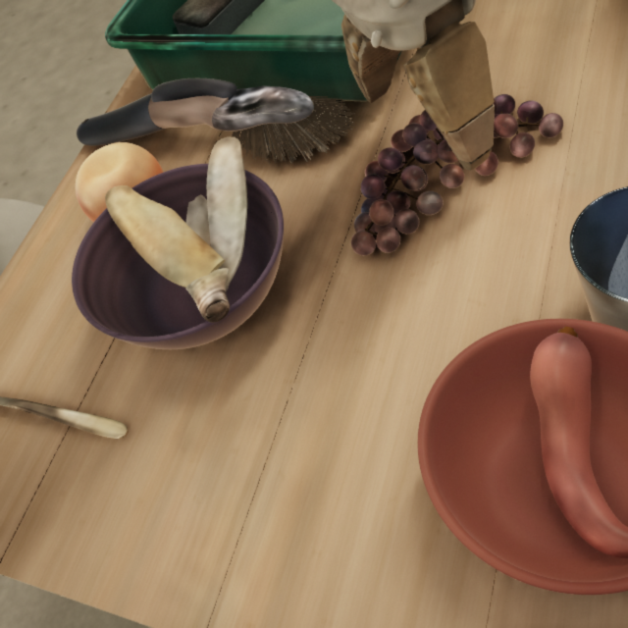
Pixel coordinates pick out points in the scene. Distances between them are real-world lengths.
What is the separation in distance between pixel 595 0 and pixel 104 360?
20.42 inches

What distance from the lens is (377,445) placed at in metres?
0.437

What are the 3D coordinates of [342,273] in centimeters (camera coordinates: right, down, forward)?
(2.1, -3.0, 51.9)

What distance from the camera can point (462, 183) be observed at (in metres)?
0.540

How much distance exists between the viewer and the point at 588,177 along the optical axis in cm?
51.3

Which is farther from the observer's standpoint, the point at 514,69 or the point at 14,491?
the point at 514,69

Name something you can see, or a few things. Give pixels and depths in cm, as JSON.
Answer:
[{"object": "banana peel", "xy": [196, 242], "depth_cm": 48.6}, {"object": "dark handled brush", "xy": [272, 105], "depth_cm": 57.0}, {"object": "fork", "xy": [78, 420], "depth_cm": 49.6}, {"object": "curved red produce", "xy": [570, 377], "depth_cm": 36.7}]

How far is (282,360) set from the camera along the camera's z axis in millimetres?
490

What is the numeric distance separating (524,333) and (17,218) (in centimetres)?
78.0

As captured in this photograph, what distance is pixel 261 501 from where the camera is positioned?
435 millimetres

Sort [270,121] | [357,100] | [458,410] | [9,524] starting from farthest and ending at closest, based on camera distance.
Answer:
1. [357,100]
2. [270,121]
3. [9,524]
4. [458,410]

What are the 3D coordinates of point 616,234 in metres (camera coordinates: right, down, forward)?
(0.183, -0.048, 0.426)

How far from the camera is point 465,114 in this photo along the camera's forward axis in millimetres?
452

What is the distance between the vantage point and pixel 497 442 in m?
0.413

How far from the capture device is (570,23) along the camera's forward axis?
61.1 cm

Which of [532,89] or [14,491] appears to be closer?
[14,491]

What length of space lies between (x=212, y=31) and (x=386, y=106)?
0.697ft

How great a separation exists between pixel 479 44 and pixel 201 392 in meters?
0.291
